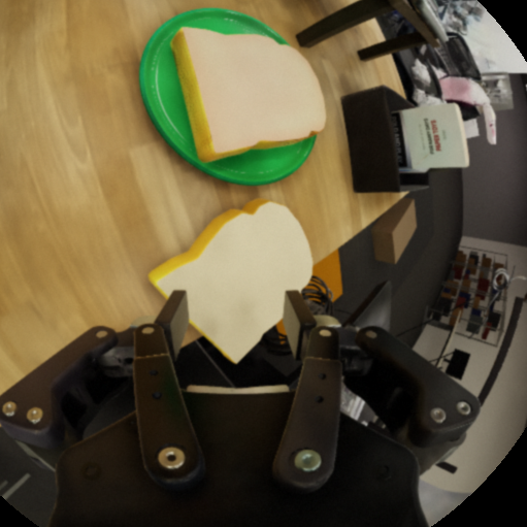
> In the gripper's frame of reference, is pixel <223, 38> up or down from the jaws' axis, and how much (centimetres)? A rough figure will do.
up: 19
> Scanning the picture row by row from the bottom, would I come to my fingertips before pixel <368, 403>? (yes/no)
no
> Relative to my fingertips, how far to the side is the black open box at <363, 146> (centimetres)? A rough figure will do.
right: 16
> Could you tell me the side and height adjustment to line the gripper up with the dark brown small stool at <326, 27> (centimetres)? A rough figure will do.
right: 10 and up: 26
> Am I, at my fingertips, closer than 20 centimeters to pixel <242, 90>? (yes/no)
yes
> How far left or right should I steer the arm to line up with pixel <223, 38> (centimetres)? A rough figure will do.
left: 1
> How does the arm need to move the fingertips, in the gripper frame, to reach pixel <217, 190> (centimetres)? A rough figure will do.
left: 2, up: 7 and forward: 7
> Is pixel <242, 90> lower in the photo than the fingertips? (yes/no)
no
